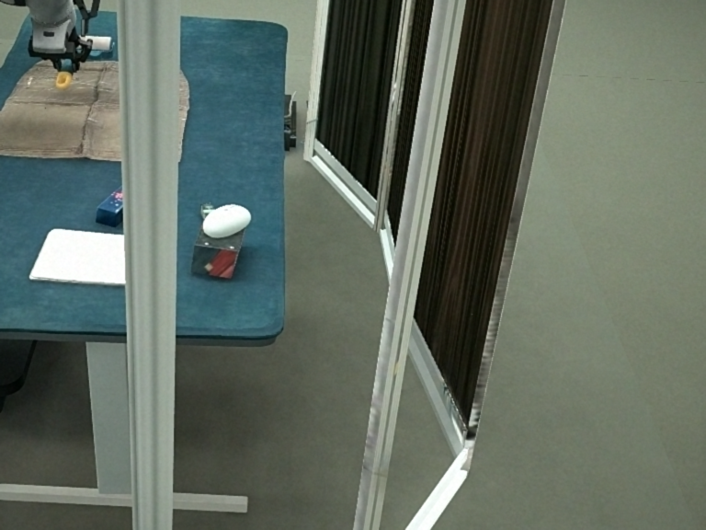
The surface at (x=12, y=95) sits 2.51 meters from the camera.
In camera coordinates, the white rectangular slab at (x=96, y=261) has a depth of 1.98 meters.
The distance from the camera to the surface at (x=17, y=135) is 2.35 meters.
As far as I can tell, the surface at (x=73, y=155) is 2.29 meters from the camera.
As far as I can tell, the surface at (x=36, y=40) is 2.12 meters from the camera.
The distance between the lens and the surface at (x=105, y=150) is 2.33 meters.
The z-distance from the camera to the surface at (x=78, y=149) is 2.32 meters.
